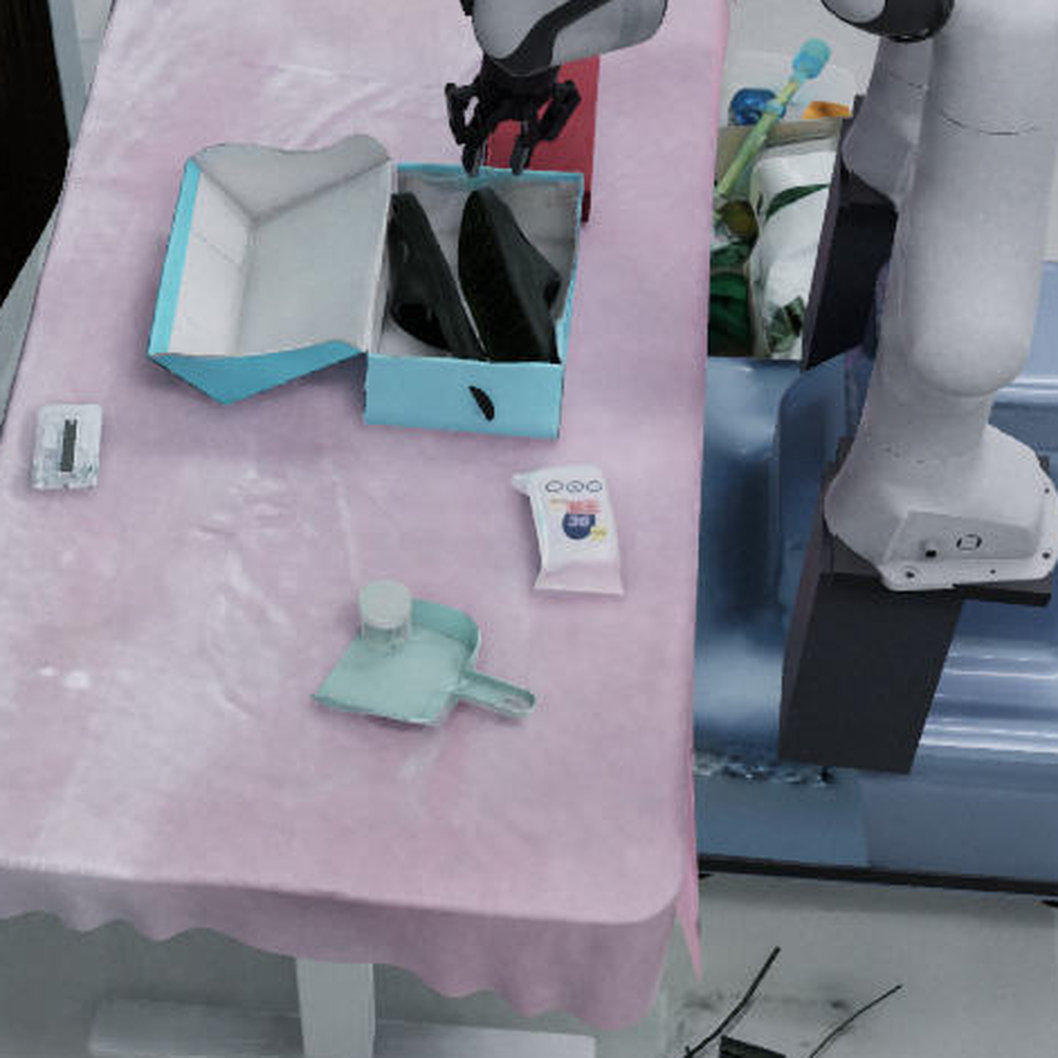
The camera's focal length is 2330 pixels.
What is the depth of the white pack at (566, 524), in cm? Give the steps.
True span ≈ 13.2 cm
Edges: (555, 467), (581, 595)
Span in the image = √((581 − 555)² + (595 − 467)²) = 131 px
Distance = focal length × true span ÷ span in the image = 2330 × 13.2 ÷ 131 = 234.8 cm
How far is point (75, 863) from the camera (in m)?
2.080
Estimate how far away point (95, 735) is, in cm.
215.3
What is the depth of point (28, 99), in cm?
317.3
